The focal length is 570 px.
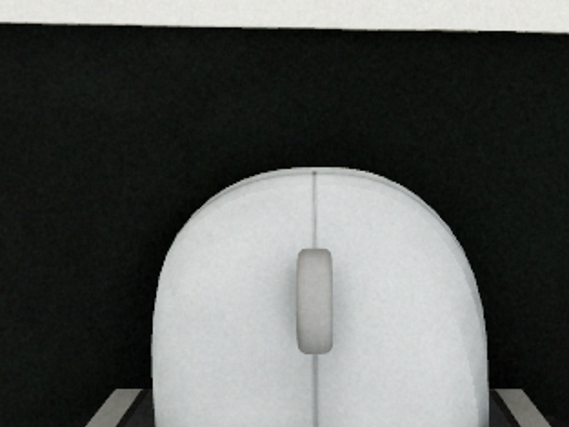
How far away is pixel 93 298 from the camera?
12.4 centimetres

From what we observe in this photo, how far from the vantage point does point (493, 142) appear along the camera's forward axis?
11.3cm

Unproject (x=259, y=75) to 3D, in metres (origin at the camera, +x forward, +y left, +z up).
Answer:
(0.115, 0.005, 0.028)

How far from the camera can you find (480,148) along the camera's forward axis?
0.11 meters

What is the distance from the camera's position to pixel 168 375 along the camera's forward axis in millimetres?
100

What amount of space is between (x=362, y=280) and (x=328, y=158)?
0.097 feet

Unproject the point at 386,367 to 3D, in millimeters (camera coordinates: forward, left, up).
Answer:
(95, -17, -25)

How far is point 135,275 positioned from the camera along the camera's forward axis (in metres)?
0.12

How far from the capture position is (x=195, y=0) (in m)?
0.11

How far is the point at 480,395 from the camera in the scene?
0.10 meters

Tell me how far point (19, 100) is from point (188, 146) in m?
0.04

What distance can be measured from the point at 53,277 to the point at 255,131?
5.2cm

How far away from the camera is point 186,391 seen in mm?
98

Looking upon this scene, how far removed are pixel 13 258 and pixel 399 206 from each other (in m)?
0.08
